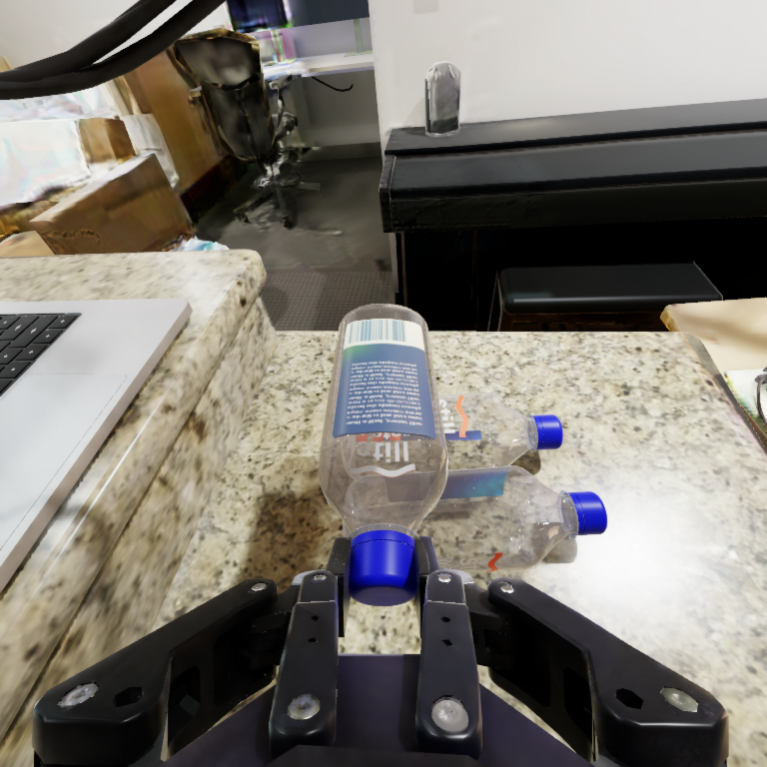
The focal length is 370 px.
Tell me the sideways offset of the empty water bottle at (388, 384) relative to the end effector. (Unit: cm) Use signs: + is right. +0.3
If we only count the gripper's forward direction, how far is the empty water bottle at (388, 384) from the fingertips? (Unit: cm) 2.3
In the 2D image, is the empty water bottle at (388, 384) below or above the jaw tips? above
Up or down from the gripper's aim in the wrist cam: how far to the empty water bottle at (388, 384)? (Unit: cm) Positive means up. +8.0
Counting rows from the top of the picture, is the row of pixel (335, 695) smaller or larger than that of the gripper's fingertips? larger
